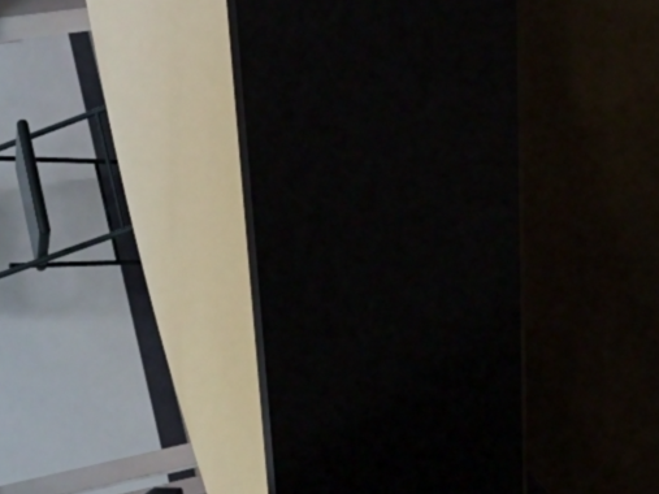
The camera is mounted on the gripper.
Please give distance of the surface at column 196, row 325 from the surface at column 348, row 258.
Answer:
354 millimeters
Please give distance of the surface at column 634, row 352 from the surface at column 490, row 164.
Answer:
102 millimeters
Please give distance of the surface at column 323, row 273 from the surface at column 465, row 352.
Answer:
9 millimeters
Does the camera see the surface at column 196, row 325 from a shorter distance than the surface at column 348, row 258?
Answer:
nope
depth of the surface at column 323, row 247
Answer:
69 millimeters
please estimate depth for the surface at column 490, row 164
Answer:
67 millimeters
what is distance of the surface at column 323, row 273 to the camera
Answer:
69 millimeters
